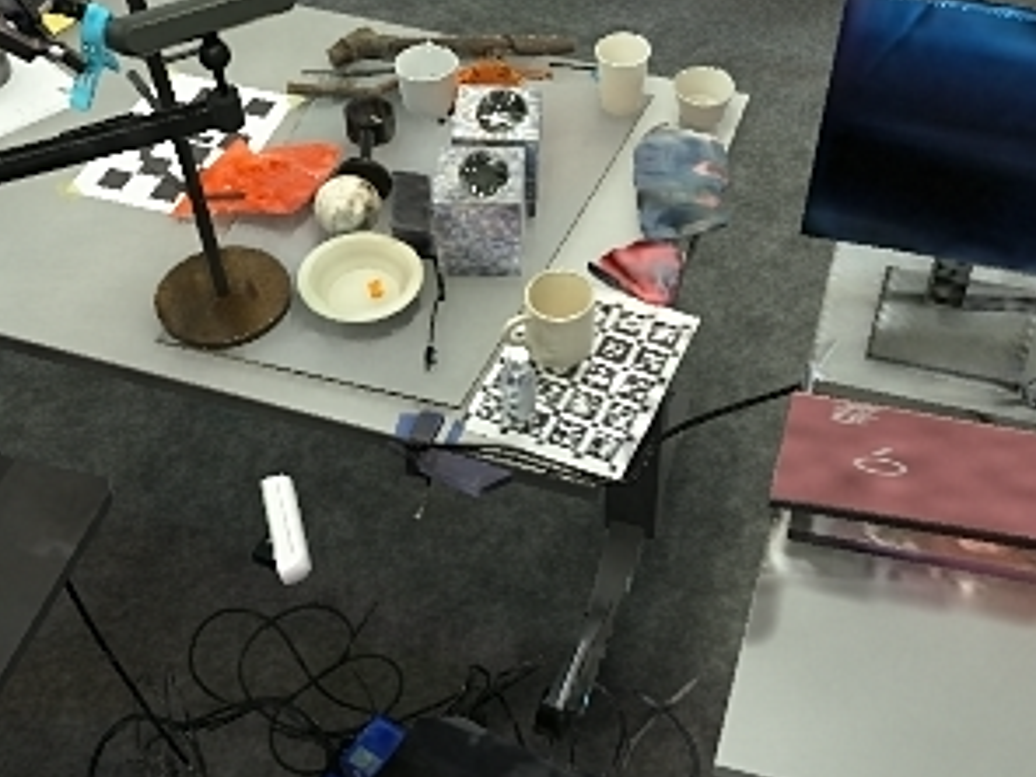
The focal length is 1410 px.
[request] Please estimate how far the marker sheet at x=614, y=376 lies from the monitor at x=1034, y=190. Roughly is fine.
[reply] 2 feet
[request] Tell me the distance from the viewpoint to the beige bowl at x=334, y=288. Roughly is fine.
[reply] 6 feet
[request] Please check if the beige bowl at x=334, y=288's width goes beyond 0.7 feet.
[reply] no
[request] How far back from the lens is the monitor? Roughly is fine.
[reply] 5 feet
